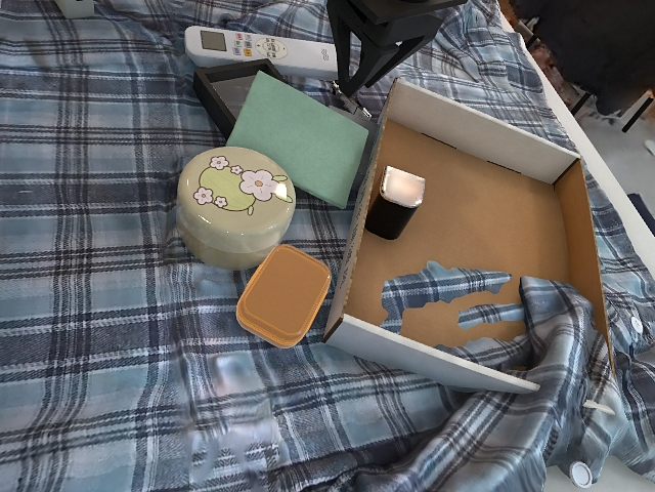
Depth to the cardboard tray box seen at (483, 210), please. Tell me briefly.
It's 44.0 cm away.
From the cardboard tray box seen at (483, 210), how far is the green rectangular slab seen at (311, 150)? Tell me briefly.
I get 16.4 cm.
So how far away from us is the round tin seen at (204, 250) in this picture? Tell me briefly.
Maybe 32.0 cm.
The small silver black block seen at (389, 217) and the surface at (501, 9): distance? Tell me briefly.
The distance is about 210.3 cm.
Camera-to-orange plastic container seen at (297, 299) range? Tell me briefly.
Looks like 31.6 cm.
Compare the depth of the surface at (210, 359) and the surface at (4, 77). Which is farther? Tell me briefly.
the surface at (4, 77)
